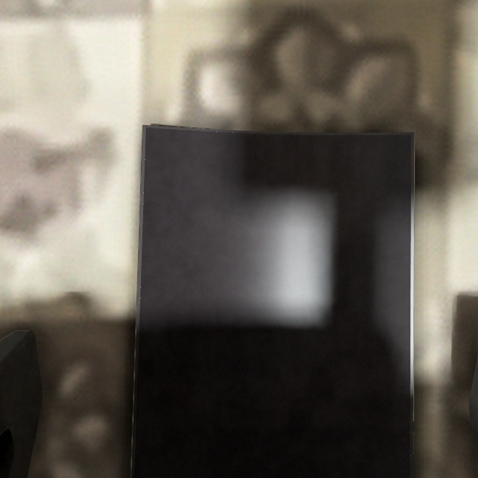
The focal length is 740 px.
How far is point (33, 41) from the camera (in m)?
0.139
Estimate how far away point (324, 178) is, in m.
0.137
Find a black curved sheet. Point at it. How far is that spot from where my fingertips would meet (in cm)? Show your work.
Where the fingertips would meet: at (254, 366), depth ≈ 11.6 cm
Black curved sheet: at (275, 249), depth ≈ 13.6 cm
Ahead = object depth - fingertip depth = 13.6 - 11.6 = 2.0 cm
Right of the fingertips ≈ 0.5 cm
Down from the fingertips ≈ -1.6 cm
Distance = sqrt(ahead^2 + right^2 + down^2) = sqrt(2.0^2 + 0.5^2 + (-1.6)^2) = 2.6 cm
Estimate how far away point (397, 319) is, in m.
0.131
